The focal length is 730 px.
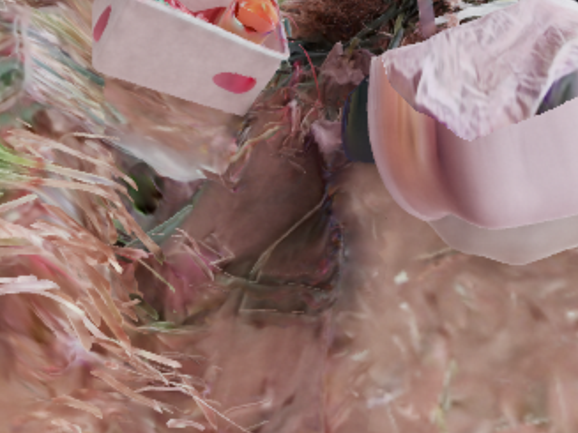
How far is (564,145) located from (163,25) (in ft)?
3.793

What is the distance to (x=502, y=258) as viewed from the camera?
1.837 meters

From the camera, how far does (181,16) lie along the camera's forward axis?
2.055 m

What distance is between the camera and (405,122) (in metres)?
1.755

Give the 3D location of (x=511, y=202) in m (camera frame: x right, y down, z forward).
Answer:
(0.491, -0.031, 1.586)

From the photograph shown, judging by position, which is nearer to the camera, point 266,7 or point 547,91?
point 547,91

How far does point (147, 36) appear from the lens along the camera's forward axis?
210.8 cm

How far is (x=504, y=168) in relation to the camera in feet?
5.224

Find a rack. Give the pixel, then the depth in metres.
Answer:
[425, 23], 2.213 metres

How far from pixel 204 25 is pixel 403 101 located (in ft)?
2.168

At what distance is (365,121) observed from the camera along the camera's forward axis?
2.029 metres

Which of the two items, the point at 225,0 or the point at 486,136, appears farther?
the point at 225,0

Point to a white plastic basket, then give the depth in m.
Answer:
(167, 39), 2.128 m

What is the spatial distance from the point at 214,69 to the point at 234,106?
16.9cm

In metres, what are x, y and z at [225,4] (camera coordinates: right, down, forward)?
(-0.211, -0.706, 2.445)

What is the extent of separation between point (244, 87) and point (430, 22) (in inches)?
23.89

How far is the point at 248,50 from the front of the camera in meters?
2.195

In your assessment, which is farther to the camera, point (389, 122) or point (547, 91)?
point (389, 122)

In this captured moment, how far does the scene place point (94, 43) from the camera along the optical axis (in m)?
2.216
